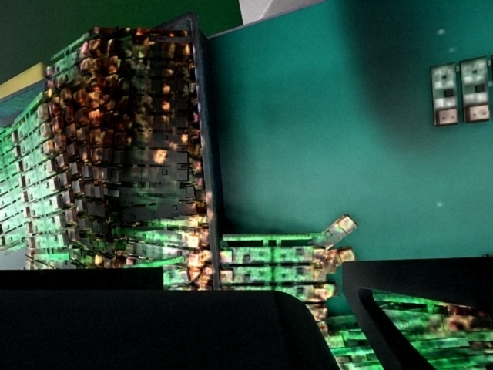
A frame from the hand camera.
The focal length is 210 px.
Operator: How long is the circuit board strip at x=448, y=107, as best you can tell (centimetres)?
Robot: approx. 3.3 centimetres
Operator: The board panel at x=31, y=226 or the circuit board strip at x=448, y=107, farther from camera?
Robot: the board panel
